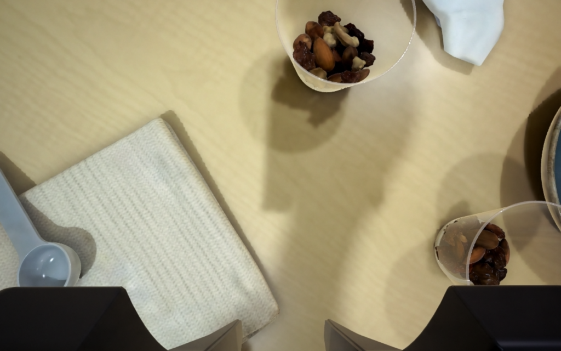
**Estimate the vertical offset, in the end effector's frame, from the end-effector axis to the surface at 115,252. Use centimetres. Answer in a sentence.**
In gripper coordinates, the vertical correction needed to align with the surface at 115,252 is 2.5 centimetres down.

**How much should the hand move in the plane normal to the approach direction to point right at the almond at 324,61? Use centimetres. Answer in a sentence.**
To center the almond at 324,61 on the tool axis, the gripper moves 3.1 centimetres right and 11.3 centimetres up.

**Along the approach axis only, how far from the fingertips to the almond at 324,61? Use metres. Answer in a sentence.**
Measured along the approach axis, the fingertips are short of the almond at 324,61 by 0.135 metres.

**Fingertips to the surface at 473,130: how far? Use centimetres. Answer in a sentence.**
From the end effector fingertips to the surface at 473,130 it is 22.6 centimetres.

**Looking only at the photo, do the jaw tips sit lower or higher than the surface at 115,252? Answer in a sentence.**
The jaw tips are lower in the photo.

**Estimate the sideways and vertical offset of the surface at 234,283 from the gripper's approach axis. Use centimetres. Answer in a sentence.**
The sideways and vertical offset from the gripper's axis to the surface at 234,283 is 3.7 centimetres left and 4.6 centimetres down.

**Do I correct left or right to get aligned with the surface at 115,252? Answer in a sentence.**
Relative to the gripper, the surface at 115,252 is on the left.

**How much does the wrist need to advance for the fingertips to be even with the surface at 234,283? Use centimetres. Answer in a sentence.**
Counting only the direction the gripper points, the surface at 234,283 is ahead of the jaw tips by 7.5 centimetres.

